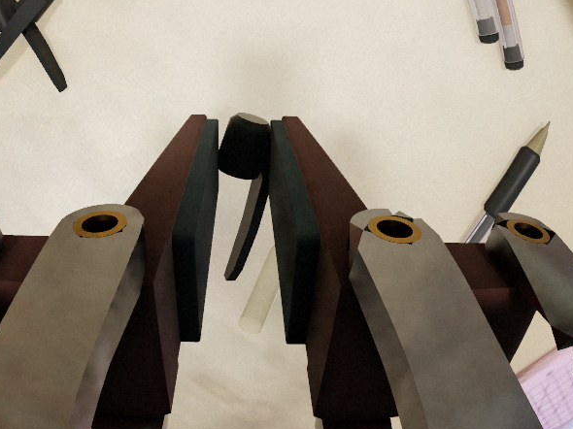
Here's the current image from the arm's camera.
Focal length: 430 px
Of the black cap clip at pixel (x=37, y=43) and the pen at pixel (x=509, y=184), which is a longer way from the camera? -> The pen is further away.
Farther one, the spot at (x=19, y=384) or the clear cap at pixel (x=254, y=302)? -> The clear cap at pixel (x=254, y=302) is further away.
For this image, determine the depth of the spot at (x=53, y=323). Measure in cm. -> The depth is 2.8 cm.
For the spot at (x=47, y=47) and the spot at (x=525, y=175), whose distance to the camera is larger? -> That would be the spot at (x=525, y=175).
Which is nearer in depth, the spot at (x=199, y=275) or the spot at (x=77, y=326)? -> Looks like the spot at (x=77, y=326).
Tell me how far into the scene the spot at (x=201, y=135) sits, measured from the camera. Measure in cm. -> Looks like 9.1 cm.
